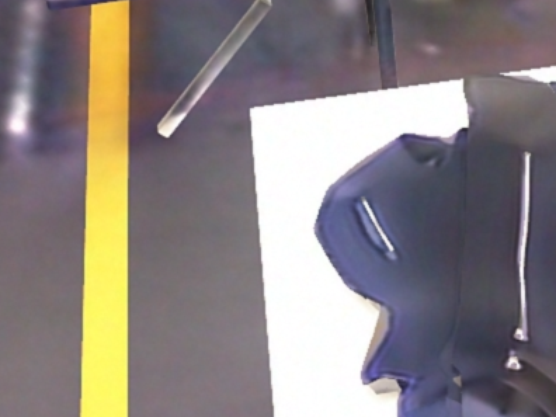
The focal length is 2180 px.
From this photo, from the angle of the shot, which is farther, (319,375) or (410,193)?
(410,193)

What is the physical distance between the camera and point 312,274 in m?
2.41

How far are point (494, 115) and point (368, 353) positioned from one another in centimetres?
40.6

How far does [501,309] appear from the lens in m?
2.28

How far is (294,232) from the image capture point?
2.46 metres

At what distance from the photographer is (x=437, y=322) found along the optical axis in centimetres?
227.3

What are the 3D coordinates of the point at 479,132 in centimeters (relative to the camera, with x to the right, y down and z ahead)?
(23.1, -8.7, 249.8)

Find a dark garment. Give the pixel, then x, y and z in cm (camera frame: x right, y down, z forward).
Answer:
(532, 259), at (27.5, 5.5, 235.6)

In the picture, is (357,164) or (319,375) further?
(357,164)

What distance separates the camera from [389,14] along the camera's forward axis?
346.7 cm

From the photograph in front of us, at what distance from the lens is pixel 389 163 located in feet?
8.15

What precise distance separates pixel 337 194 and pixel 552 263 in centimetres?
26.8

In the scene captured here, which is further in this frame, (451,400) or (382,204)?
(382,204)

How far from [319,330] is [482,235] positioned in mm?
209

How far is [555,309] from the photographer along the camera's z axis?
7.544 feet

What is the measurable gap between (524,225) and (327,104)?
0.34m

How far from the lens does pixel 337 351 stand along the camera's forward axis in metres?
2.32

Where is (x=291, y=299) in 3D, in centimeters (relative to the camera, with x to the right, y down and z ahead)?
(1.5, 10.0, 238.3)
